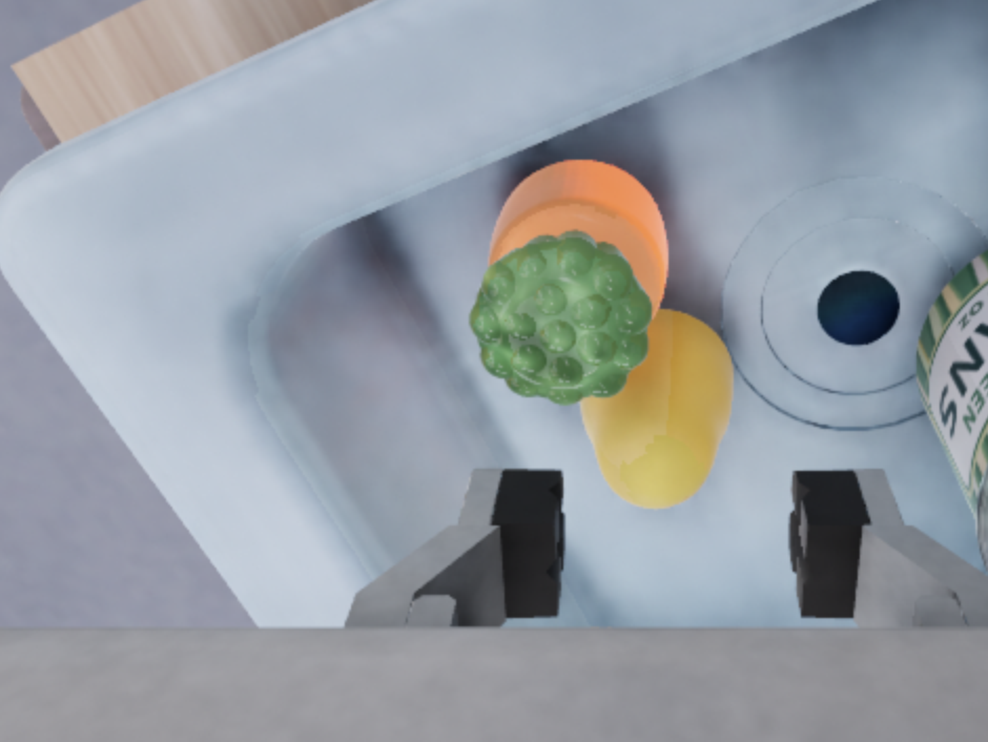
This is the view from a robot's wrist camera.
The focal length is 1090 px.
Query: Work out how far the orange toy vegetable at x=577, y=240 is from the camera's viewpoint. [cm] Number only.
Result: 18.7
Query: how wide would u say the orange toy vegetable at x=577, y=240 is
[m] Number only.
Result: 0.034
